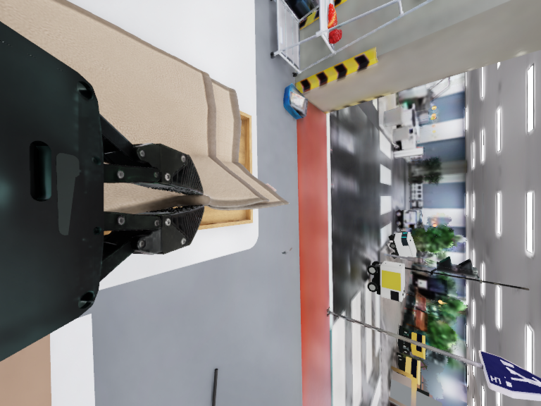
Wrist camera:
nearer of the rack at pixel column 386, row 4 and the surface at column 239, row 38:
The surface at column 239, row 38
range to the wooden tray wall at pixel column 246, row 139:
491 mm
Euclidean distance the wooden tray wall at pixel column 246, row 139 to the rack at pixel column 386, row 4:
1727 mm
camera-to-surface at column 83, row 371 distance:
854 mm
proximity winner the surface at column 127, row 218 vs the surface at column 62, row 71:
The surface at column 62, row 71
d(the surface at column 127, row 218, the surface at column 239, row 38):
568 mm
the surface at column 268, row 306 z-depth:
1814 mm
